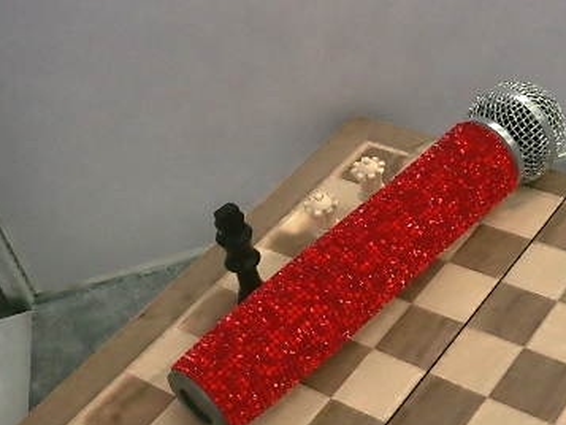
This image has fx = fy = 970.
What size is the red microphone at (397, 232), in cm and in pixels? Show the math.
Real size ~ 22.3 cm
Endpoints: (189, 413), (553, 98)
Size in pixels = sqrt((553 - 189)**2 + (413 - 98)**2) = 481 px
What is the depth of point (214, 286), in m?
0.461
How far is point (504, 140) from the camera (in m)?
0.450
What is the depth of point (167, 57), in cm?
50.1
